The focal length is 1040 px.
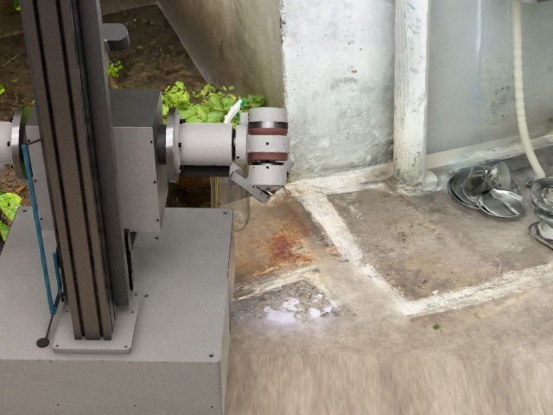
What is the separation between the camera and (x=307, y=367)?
274.5cm

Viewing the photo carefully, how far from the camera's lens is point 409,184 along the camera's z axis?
3413 mm

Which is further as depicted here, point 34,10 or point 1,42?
point 1,42

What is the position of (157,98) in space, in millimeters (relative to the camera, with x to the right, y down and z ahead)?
(-260, -239, 2266)

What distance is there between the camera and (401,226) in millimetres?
3261

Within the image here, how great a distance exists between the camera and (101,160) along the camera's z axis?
2.06m

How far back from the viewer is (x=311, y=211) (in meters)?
3.31

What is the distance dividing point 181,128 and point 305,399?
82.2cm

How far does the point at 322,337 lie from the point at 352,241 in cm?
44.2

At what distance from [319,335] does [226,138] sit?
0.81 m

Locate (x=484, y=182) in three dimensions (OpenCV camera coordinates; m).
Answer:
(0.691, -0.082, 3.440)

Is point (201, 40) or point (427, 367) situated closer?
point (427, 367)

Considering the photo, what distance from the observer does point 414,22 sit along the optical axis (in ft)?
10.09

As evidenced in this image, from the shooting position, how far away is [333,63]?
3.19 m

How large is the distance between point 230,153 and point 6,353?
64.6 cm

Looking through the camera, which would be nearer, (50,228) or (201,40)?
(50,228)

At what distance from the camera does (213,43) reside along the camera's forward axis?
12.522 feet

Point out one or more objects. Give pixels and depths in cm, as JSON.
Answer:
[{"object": "white pipe", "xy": [408, 160], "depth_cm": 335.9}, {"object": "small steel plate", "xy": [500, 199], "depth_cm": 336.8}, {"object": "large steel plate", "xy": [454, 180], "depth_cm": 347.8}]
